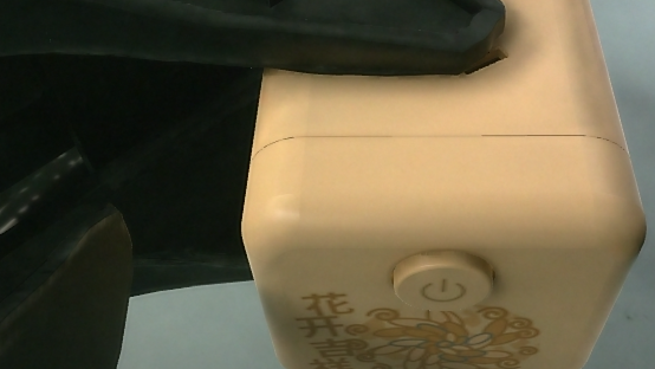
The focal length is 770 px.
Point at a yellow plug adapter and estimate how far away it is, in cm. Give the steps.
Pixel: (451, 237)
Edge pixels: (249, 170), (633, 170)
Apparent size = 633 − 249 = 384 px
Physical size ≈ 5.4 cm
Depth = focal length × physical size ÷ apparent size = 770 × 5.4 ÷ 384 = 10.8 cm
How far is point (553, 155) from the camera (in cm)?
10.6
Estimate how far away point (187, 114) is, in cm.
19.5
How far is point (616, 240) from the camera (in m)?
0.102
